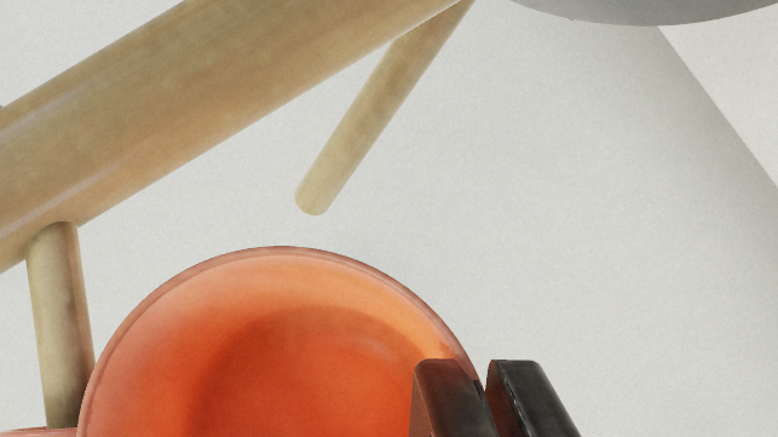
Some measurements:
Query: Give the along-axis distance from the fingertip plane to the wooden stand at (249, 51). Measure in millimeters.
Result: 37
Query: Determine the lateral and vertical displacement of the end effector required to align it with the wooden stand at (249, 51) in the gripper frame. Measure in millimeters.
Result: left 30, then up 46
